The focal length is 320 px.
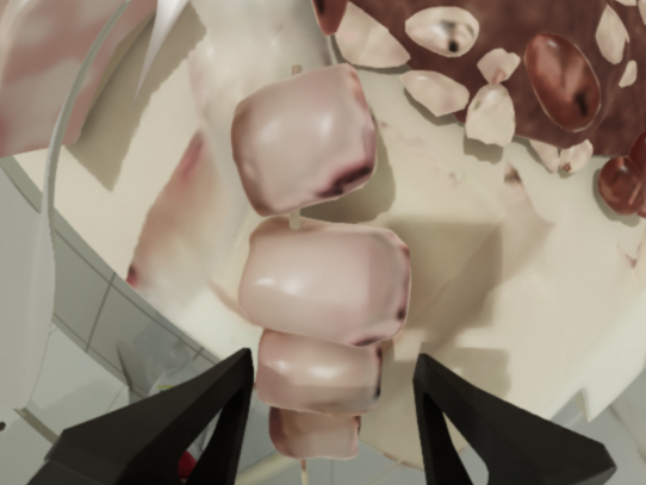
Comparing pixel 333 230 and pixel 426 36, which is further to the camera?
pixel 333 230

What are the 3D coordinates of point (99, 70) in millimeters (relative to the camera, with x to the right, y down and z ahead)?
(-86, -66, 89)

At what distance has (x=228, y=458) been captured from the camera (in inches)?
3.15

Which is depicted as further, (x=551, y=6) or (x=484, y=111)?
(x=484, y=111)

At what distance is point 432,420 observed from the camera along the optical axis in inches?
3.51

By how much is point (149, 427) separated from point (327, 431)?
0.080 meters

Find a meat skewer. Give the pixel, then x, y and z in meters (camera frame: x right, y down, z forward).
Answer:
[331, 138], at (0.002, -0.023, 0.069)

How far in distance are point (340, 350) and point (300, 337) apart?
1.4 centimetres

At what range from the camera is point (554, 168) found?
9.9 centimetres

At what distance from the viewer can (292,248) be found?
0.292 ft

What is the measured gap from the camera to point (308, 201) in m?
0.081

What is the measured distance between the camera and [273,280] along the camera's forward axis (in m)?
0.086

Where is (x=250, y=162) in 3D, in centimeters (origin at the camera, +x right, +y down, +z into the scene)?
(-1.8, -2.0, 7.6)

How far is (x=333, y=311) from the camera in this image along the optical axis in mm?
85

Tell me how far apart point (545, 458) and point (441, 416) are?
0.187ft

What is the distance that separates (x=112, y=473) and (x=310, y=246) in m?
0.073

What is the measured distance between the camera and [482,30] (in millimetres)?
65
